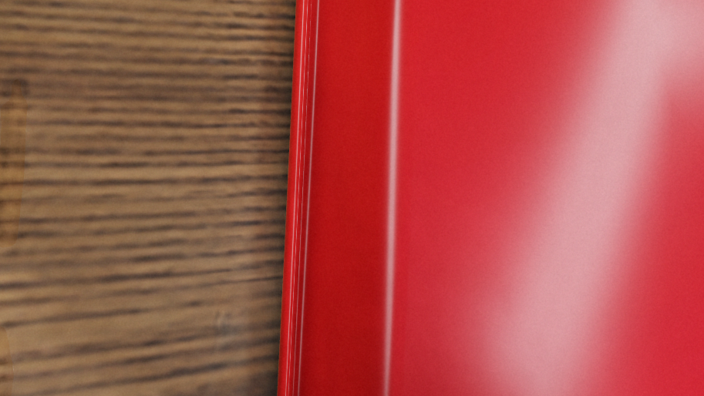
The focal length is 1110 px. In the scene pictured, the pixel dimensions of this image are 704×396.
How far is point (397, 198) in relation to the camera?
0.203 meters

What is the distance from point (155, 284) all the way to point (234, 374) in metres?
0.023

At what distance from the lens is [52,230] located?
18.5 cm

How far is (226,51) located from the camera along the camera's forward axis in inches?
8.05

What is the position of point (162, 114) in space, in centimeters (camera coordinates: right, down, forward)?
(-3.3, -1.5, 19.7)

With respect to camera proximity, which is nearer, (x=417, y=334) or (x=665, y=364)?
(x=417, y=334)

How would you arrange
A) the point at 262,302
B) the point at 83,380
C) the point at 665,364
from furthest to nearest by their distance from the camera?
the point at 665,364 → the point at 262,302 → the point at 83,380

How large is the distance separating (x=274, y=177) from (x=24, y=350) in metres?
0.056

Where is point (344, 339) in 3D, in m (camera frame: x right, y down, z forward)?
(-0.001, 0.026, 0.205)

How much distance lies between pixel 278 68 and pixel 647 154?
0.086 metres

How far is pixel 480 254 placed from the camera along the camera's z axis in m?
0.214

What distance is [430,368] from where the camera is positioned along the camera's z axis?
0.207m

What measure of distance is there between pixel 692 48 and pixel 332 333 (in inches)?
4.35

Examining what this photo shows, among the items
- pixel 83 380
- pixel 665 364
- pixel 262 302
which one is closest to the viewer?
pixel 83 380

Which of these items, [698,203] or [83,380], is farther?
[698,203]

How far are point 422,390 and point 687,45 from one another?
0.105 metres

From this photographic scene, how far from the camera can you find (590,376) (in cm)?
23.2

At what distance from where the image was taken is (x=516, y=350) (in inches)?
8.65

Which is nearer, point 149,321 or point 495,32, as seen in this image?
point 149,321

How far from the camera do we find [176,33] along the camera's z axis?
7.82 inches

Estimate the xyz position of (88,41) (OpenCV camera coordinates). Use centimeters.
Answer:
(-4.5, -2.7, 18.9)

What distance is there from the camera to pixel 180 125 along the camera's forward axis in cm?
19.9
